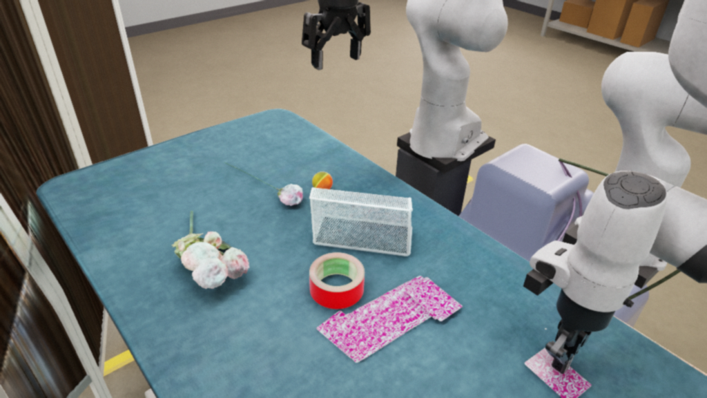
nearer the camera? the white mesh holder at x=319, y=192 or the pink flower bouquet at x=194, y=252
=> The pink flower bouquet
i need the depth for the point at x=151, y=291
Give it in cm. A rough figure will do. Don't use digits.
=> Ninety-three centimetres
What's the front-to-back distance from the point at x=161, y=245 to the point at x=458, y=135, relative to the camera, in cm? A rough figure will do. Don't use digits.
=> Twenty-two centimetres
